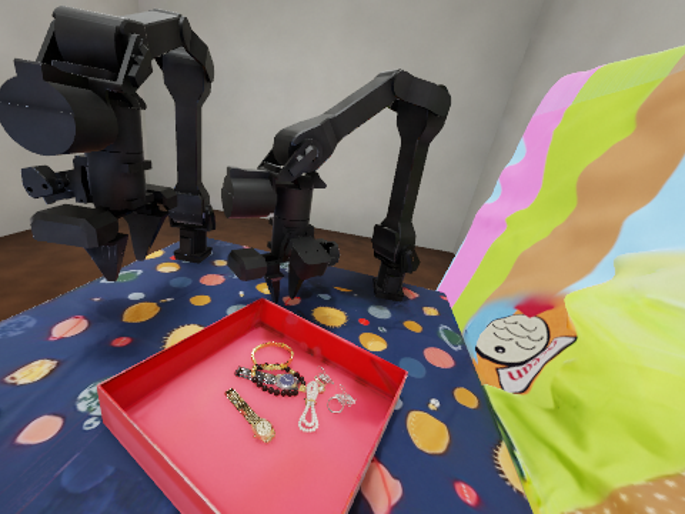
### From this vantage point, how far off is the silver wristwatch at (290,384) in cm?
35.1 cm

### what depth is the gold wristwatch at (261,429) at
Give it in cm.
28.9 cm

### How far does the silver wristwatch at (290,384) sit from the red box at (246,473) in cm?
10.6 cm

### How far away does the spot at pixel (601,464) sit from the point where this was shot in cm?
33.9 cm

